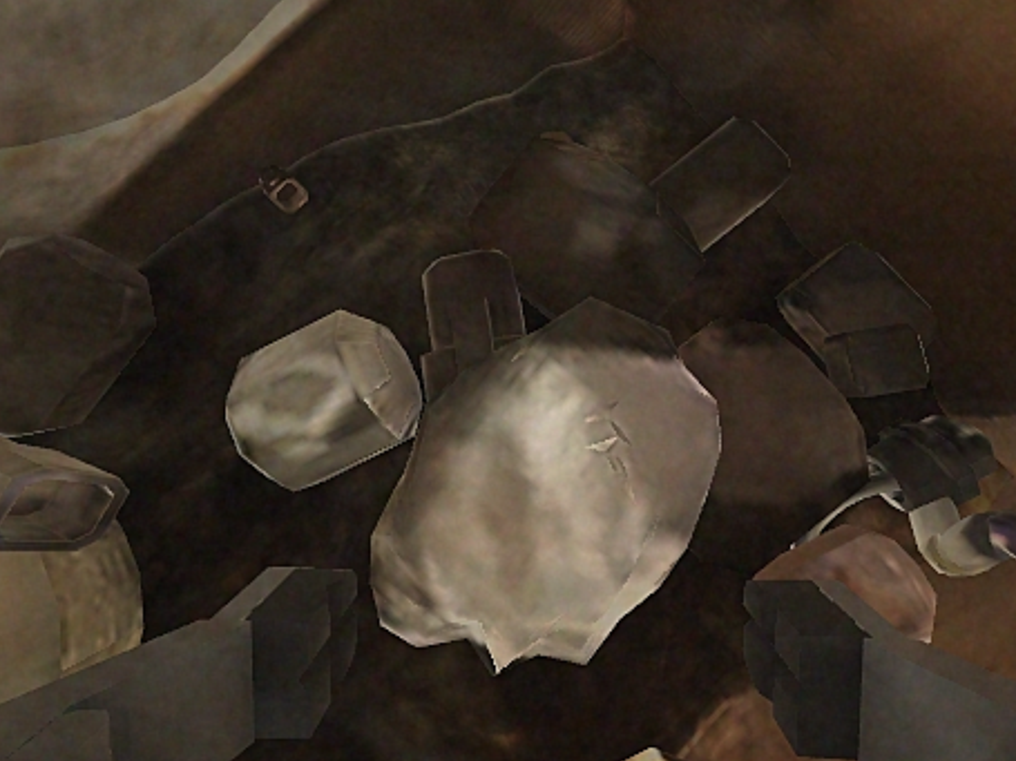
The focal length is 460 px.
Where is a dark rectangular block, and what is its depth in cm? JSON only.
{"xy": [735, 164], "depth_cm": 16.5}
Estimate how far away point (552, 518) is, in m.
0.09
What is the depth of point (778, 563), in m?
0.14
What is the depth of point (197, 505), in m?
0.13
